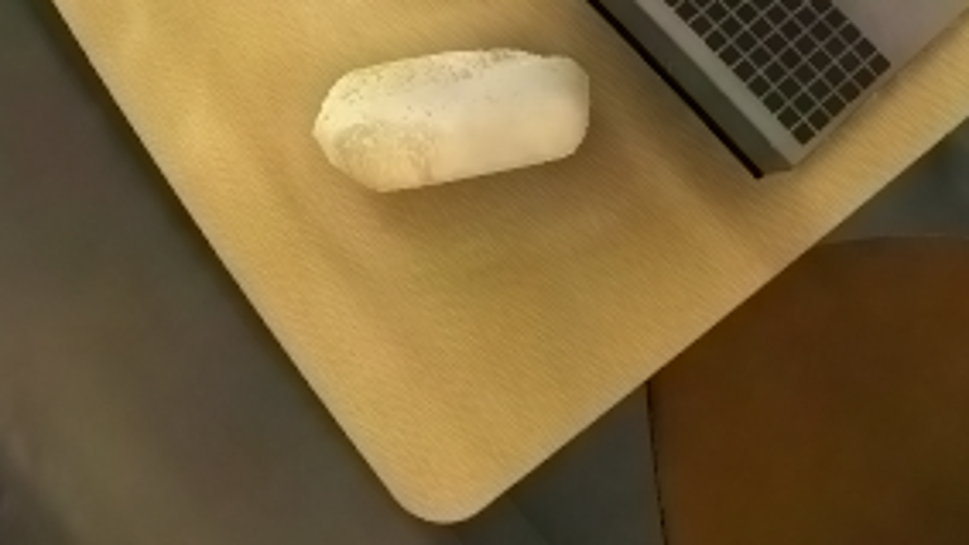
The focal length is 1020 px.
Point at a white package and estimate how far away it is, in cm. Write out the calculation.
Pixel: (419, 118)
Opposite edges: (315, 139), (588, 93)
Span in the image = sqrt((588 - 315)**2 + (139 - 93)**2) = 277 px
Real span ~ 20.9 cm
Distance from the camera = focal length * real span / span in the image = 1020 * 20.9 / 277 = 77.0 cm
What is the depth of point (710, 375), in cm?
105.9
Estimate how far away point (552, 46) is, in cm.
81.8
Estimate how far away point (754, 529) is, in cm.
105.2
